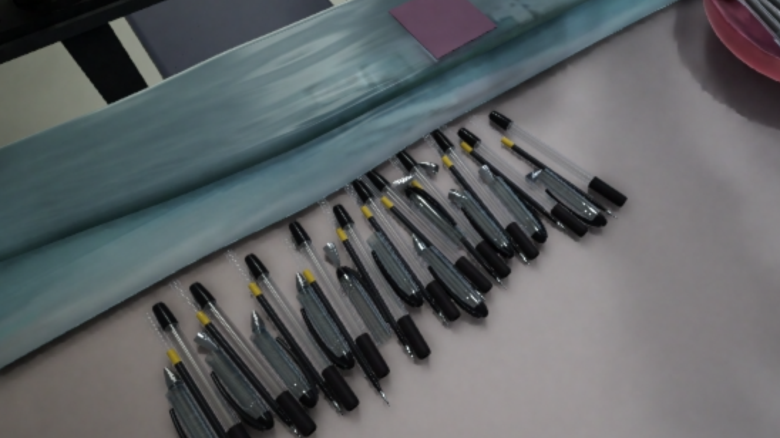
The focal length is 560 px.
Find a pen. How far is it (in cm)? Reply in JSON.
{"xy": [762, 2], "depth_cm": 47.3}
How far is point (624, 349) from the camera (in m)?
0.36
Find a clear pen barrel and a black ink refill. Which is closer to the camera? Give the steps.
Clear pen barrel: at (572, 169), depth ≈ 41.8 cm
Black ink refill: at (271, 400), depth ≈ 33.0 cm
Depths: 33.0 < 41.8
Closer to the camera: black ink refill
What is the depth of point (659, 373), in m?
0.35
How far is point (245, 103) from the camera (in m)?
0.40
